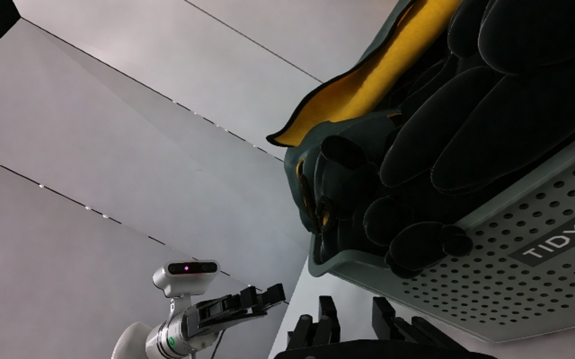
[request] Could you tell me how far to the left or right pixel column 574, row 267 is from the fingers (centimetres)? No need to be exact.
[reply] right: 15
[request] Ignoring left-right and up-down, how far ahead of the fingers along the tool axis is pixel column 437, row 98 (centimetres)? No need to be exact. Just the number.
[reply] 2
[request] To get the tool pointing straight at pixel column 455, row 6, which way do I go and by how much (centimetres)? No need to be exact.
[reply] right: 8 and up: 20
[request] Sideways and up-down adjustment to point the claw at pixel column 437, row 98 (centimetres)? No need to be exact.
[reply] right: 6 and up: 13
[request] With 9 cm more along my pointing direction, would I still be short of pixel column 455, row 6? (yes/no)
[reply] No
[request] How much more forward travel do the fingers need to be level with pixel column 574, row 267 (centimetres)? No need to be exact. Just the number.
[reply] 2
